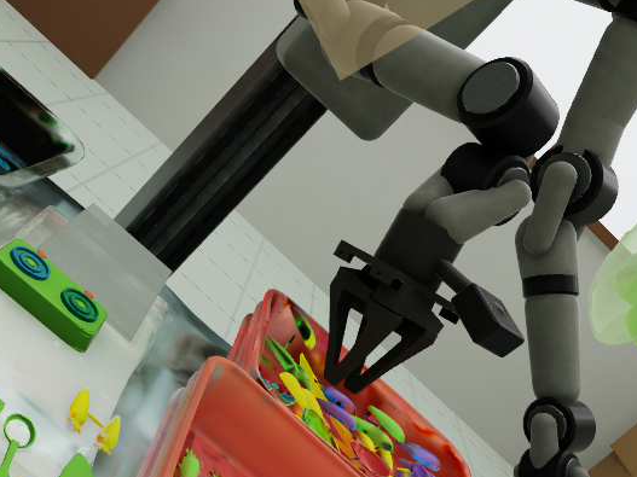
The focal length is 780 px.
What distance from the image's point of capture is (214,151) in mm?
1090

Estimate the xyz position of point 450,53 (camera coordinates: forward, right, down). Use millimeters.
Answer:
(661, 109, -153)

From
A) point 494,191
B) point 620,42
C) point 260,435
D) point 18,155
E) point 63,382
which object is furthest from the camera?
point 620,42

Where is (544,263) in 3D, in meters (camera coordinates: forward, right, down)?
(0.925, 0.262, 0.030)

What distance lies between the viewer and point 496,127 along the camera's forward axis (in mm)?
598

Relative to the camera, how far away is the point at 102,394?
507mm

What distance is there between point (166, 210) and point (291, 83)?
0.825 ft

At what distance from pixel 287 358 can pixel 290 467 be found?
0.158 m

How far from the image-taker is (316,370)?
735 mm

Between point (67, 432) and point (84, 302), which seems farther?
point (84, 302)

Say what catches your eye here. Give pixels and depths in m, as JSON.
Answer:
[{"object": "green toy stove", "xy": [70, 324], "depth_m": 0.518}]

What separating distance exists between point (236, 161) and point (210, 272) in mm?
1490

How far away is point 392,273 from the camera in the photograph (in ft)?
1.854

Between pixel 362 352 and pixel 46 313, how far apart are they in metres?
0.230

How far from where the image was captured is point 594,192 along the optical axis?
91.0cm

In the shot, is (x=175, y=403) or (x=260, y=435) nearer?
(x=175, y=403)

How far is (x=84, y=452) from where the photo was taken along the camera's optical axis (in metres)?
0.446

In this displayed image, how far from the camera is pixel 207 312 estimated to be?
89.40 inches
